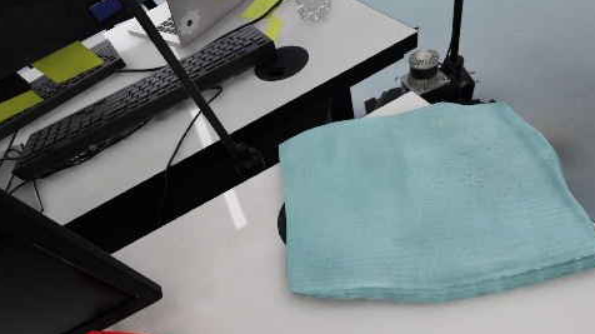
Query: Is the teal towel more than 14 centimeters wide, edge to edge?
Result: Yes
Query: What's the depth to the teal towel (cm)? Number only.
Result: 31.0
Query: I need the actual distance from the teal towel near (445, 165) to the black keyboard near (113, 121), not the on-screen one. I need it in cm. Number only.
Result: 45.9
